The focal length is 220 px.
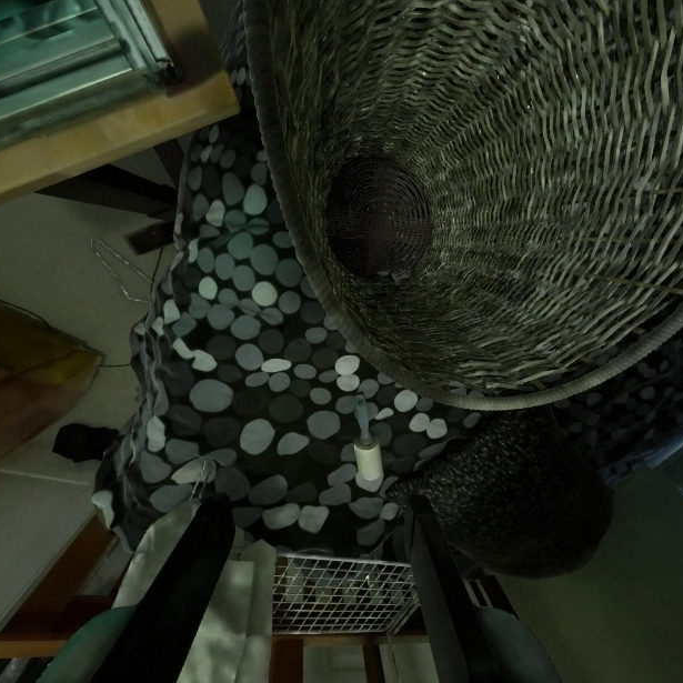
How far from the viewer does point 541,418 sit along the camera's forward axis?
49.6 centimetres

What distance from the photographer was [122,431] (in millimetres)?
693

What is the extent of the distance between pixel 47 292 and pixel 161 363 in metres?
1.136

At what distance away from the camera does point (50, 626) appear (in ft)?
1.504

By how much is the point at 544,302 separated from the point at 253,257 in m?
0.367

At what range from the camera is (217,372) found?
42.0 centimetres

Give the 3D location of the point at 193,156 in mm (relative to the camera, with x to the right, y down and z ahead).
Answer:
(-248, -314, 355)

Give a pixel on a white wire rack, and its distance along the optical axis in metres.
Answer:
(292, 554), 0.425 metres

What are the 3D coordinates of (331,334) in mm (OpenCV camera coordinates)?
(-19, -15, 415)

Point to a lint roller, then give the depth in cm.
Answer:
(365, 458), 50.6 cm

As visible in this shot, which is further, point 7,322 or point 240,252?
point 7,322

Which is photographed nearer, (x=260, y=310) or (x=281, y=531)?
(x=260, y=310)

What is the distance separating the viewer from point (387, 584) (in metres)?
0.821

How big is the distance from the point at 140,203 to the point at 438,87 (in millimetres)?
617

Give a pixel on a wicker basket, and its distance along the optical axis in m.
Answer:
(292,60), 0.086 m

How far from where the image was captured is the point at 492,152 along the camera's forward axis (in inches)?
9.09

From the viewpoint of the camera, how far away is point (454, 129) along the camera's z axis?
9.27 inches

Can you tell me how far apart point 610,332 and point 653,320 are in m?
0.682

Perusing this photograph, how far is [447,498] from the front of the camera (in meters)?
0.534

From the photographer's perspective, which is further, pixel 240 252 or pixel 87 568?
pixel 87 568

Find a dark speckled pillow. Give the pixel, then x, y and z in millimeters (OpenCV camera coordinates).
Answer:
[488, 502], at (342, 372, 511)
